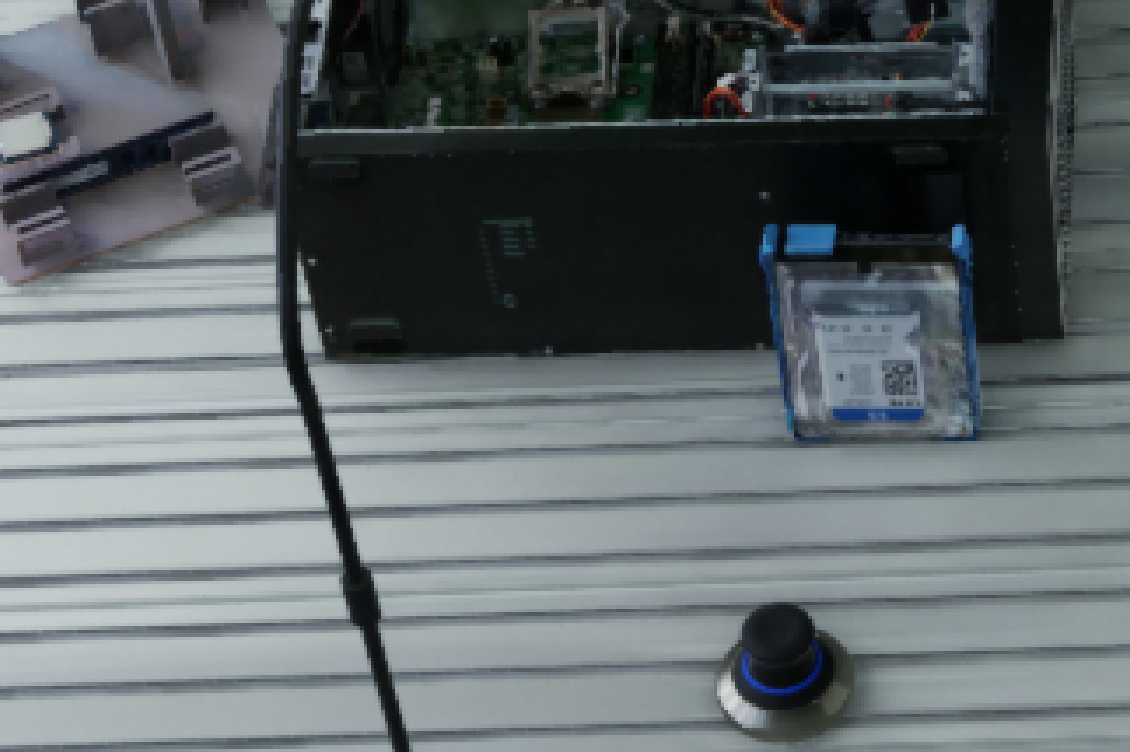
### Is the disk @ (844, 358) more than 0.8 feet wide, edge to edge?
No

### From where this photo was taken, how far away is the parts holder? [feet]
9.5 feet

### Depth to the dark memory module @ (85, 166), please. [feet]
9.2 feet

